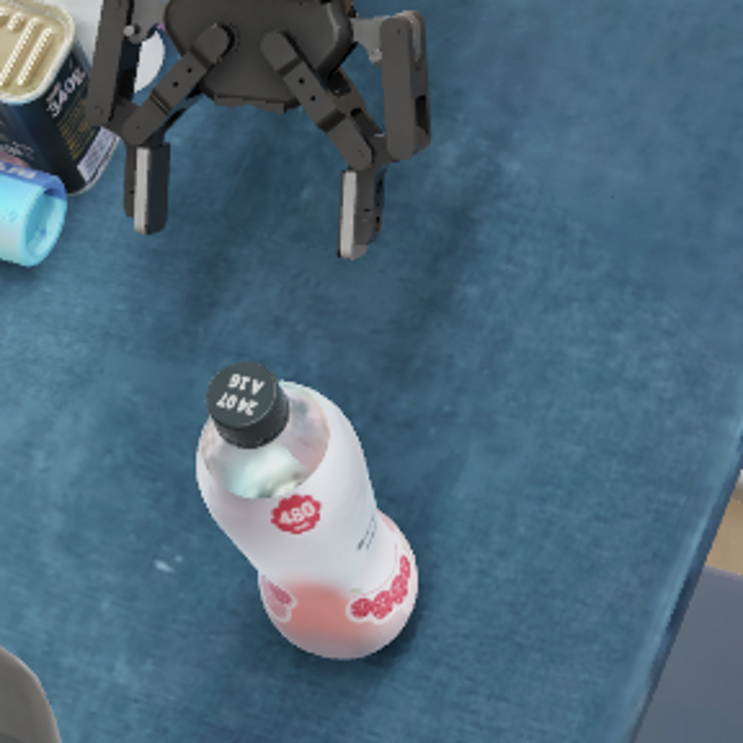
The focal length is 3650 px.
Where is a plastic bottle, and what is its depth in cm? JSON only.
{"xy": [316, 581], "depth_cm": 153.3}
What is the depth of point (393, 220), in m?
1.713
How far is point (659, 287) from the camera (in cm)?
165.8
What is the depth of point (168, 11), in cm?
154.4
